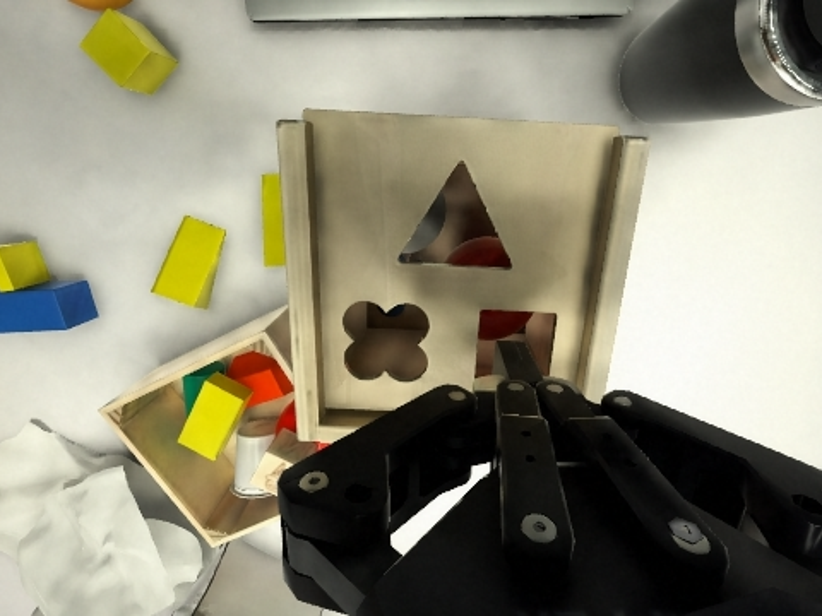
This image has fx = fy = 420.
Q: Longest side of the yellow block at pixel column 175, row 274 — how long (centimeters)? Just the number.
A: 6.0
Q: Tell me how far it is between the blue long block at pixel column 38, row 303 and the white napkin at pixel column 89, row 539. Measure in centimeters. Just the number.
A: 18.0
